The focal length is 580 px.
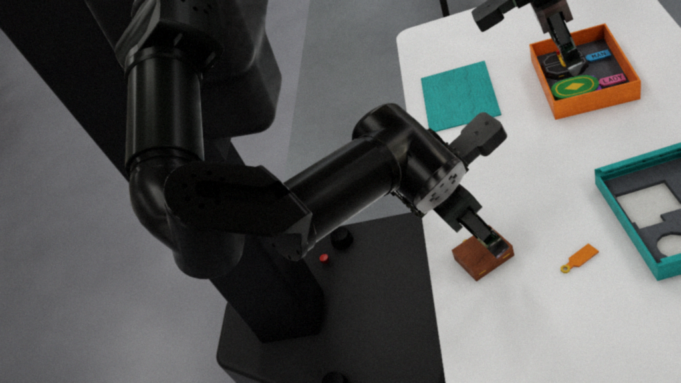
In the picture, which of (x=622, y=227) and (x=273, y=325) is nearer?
(x=622, y=227)

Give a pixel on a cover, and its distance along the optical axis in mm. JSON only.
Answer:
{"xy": [455, 94], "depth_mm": 1319}

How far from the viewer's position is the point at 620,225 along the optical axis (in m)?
0.952

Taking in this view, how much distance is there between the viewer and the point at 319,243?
70.56 inches

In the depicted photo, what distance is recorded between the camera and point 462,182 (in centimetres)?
113.3

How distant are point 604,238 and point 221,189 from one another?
669 mm

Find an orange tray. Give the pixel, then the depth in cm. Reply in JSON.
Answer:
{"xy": [626, 91], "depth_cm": 111.5}

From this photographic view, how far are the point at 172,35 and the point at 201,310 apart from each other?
1657 millimetres

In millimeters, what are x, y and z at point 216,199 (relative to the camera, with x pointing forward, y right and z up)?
(548, -117, -7)

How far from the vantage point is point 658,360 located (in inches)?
31.12

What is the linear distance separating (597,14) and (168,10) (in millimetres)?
1062

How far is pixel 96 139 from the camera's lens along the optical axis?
1.096 m

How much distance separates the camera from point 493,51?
139.0cm

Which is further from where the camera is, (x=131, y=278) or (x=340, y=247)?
(x=131, y=278)

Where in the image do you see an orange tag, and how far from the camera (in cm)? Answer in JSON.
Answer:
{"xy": [589, 252], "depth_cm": 93.2}

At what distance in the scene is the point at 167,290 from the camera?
7.647 ft

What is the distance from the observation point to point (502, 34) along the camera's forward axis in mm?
1424

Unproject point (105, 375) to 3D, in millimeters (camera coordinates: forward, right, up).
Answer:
(2130, -859, -672)

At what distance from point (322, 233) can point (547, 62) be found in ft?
2.780

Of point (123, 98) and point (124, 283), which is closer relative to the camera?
point (123, 98)
